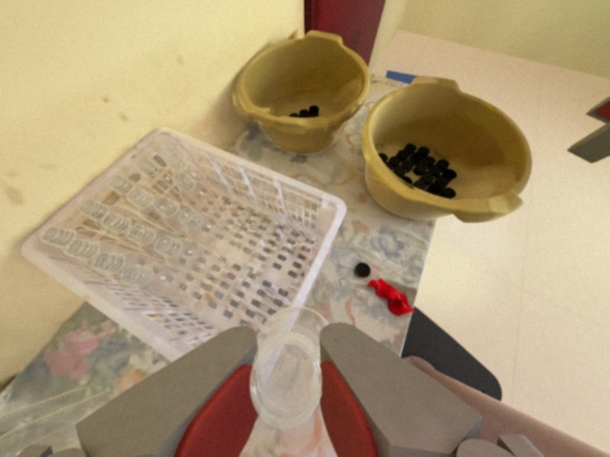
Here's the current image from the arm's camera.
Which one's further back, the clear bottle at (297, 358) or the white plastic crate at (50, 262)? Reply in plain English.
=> Of the clear bottle at (297, 358) and the white plastic crate at (50, 262), the more distant from the viewpoint is the white plastic crate.
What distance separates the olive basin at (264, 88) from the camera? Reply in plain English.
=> Relative to the camera, the olive basin at (264, 88) sits at a depth of 23.5 inches.
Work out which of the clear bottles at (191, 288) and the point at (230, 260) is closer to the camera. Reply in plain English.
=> Looking at the clear bottles at (191, 288) and the point at (230, 260), the camera sits closer to the clear bottles at (191, 288).
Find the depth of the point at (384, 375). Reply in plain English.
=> Seen from the camera, the point at (384, 375) lies at a depth of 2.4 inches.
